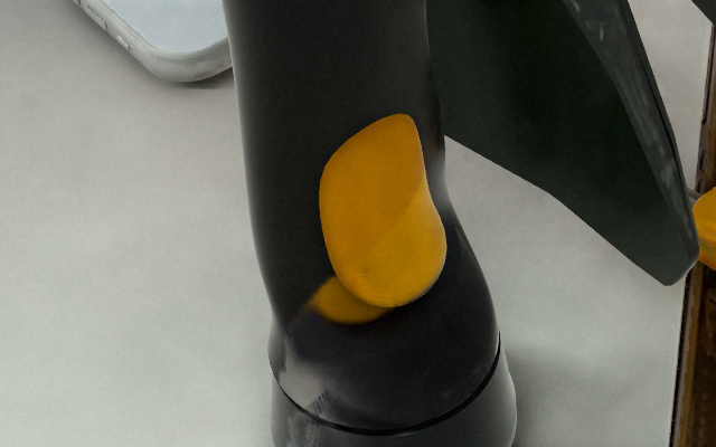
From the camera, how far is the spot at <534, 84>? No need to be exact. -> 30cm.
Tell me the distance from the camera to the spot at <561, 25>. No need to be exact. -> 29cm.
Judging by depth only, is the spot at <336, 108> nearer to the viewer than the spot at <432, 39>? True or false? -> True.
